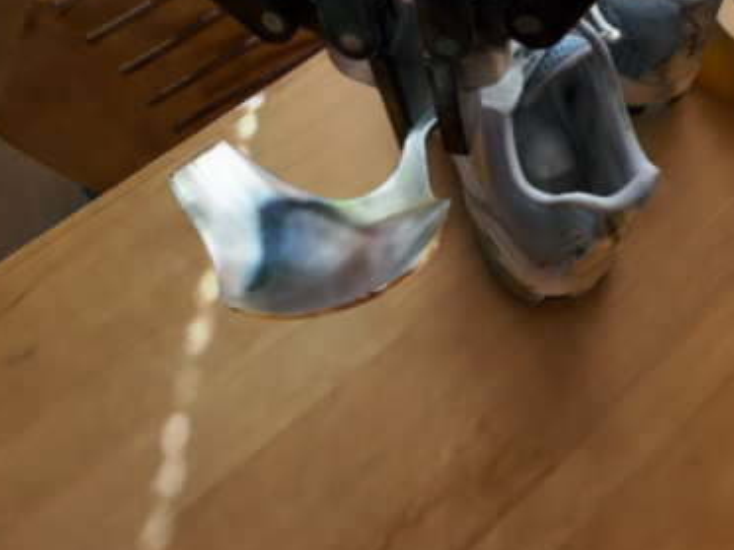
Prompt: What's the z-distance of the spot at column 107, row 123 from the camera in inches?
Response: 22.1 inches

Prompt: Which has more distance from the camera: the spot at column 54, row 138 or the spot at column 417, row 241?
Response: the spot at column 54, row 138

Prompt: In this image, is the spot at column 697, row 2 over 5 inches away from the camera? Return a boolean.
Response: true

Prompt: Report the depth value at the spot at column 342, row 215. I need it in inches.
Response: 5.8 inches

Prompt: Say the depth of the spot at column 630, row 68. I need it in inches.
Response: 14.6 inches

